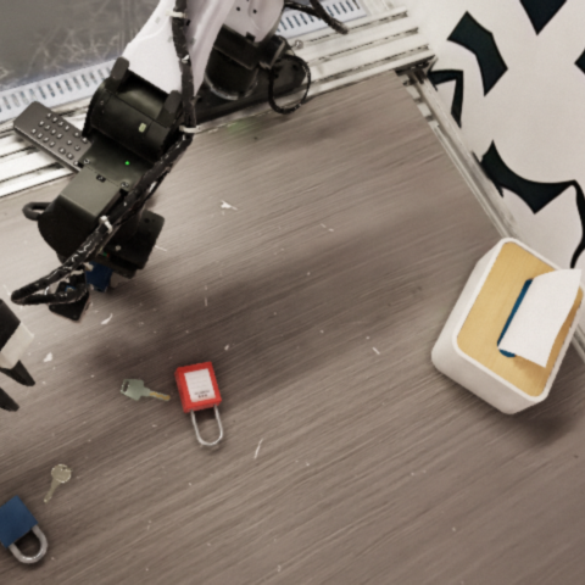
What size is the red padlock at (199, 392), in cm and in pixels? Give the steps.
Real size ~ 8.8 cm
Edges: (192, 364), (213, 445)
Apparent size = sqrt((213 - 192)**2 + (445 - 364)**2) = 84 px
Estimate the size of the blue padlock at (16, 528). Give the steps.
Real size ~ 6.2 cm
Edges: (0, 507), (40, 559)
Apparent size = sqrt((40 - 0)**2 + (559 - 507)**2) = 66 px
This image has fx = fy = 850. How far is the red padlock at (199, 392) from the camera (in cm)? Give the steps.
Distance = focal length * real size / apparent size = 850 * 8.8 / 84 = 89.0 cm
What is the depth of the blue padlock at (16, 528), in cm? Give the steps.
Distance = focal length * real size / apparent size = 850 * 6.2 / 66 = 79.8 cm
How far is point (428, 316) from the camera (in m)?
1.023
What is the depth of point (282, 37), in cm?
110.0
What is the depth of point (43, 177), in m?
0.974
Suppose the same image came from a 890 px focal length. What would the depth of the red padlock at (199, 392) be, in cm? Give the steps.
Distance = focal length * real size / apparent size = 890 * 8.8 / 84 = 93.2 cm
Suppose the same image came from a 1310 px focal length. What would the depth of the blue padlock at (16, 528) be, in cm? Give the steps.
Distance = focal length * real size / apparent size = 1310 * 6.2 / 66 = 123.1 cm
